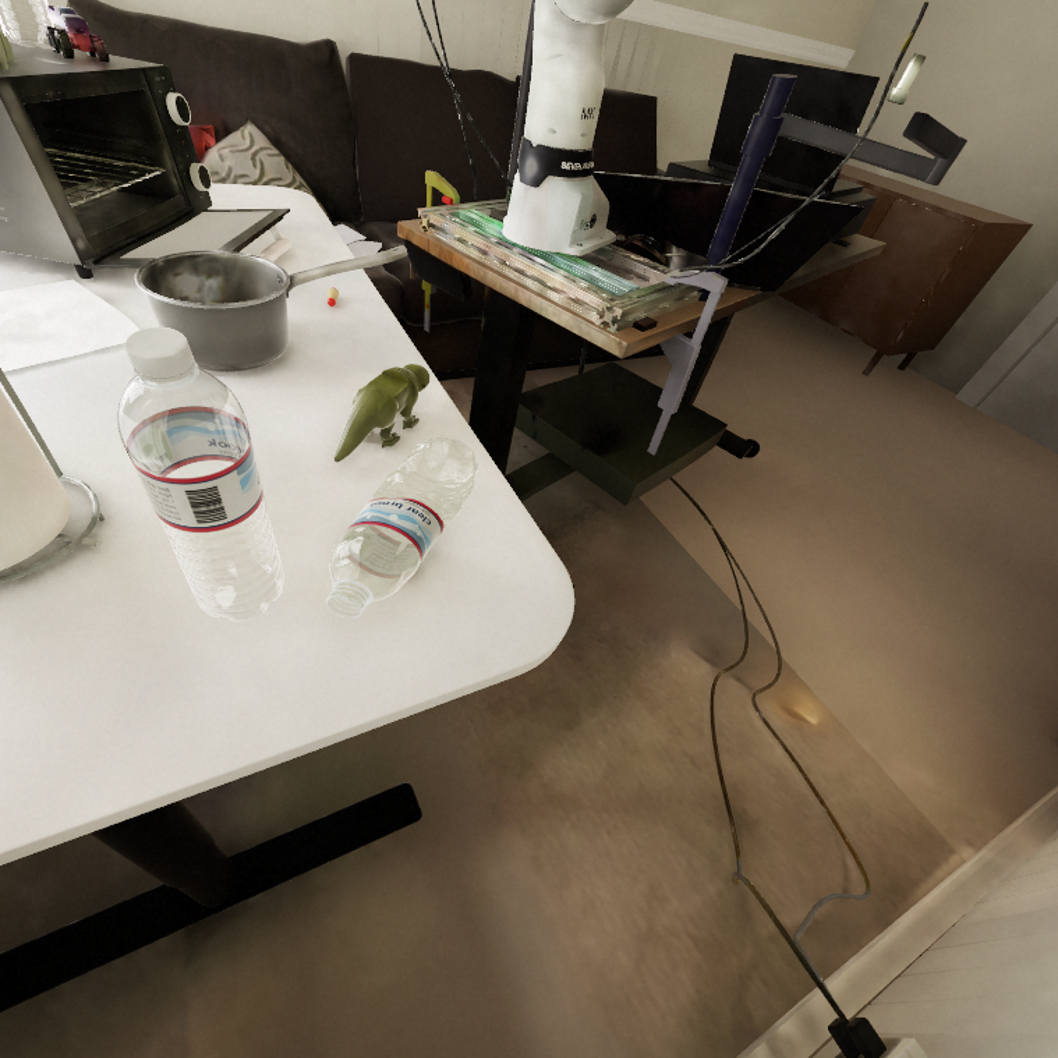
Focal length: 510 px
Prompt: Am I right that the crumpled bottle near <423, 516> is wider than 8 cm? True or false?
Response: False.

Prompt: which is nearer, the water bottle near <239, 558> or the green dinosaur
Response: water bottle

